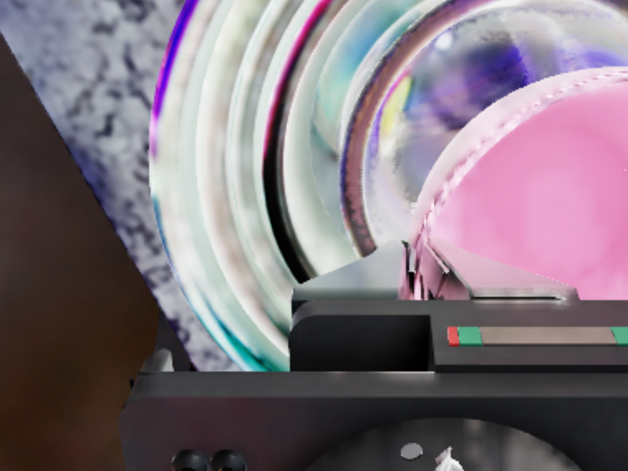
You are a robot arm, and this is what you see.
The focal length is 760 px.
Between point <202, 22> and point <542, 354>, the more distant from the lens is point <202, 22>.
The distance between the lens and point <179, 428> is 12.2 centimeters.
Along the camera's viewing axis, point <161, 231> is 28.9 centimeters out.
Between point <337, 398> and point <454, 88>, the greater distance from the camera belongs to point <454, 88>.
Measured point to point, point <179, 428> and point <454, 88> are 23.1 centimeters apart.
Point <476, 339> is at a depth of 12.4 centimeters.
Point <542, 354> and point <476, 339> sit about 1.1 centimeters from each other.
